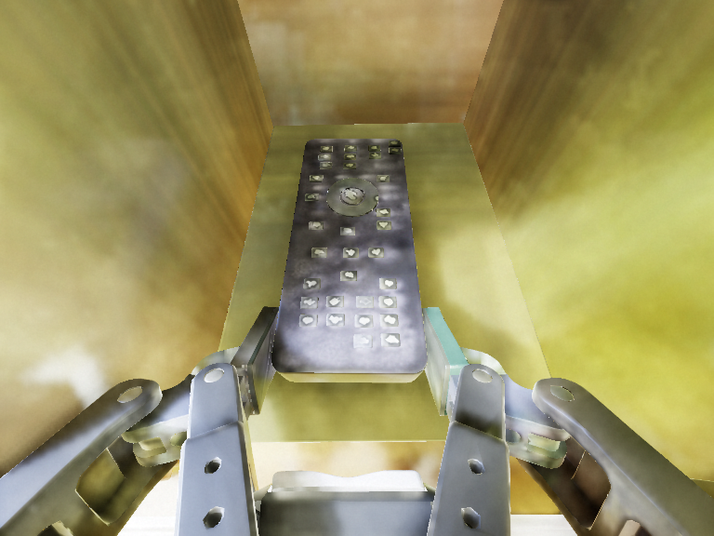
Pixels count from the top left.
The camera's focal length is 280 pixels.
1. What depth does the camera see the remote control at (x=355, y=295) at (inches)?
About 4.6 inches.
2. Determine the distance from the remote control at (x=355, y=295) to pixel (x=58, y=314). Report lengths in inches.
About 3.4 inches.
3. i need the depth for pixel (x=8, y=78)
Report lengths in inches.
About 2.3 inches.
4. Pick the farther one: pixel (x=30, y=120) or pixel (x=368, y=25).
Pixel (x=368, y=25).
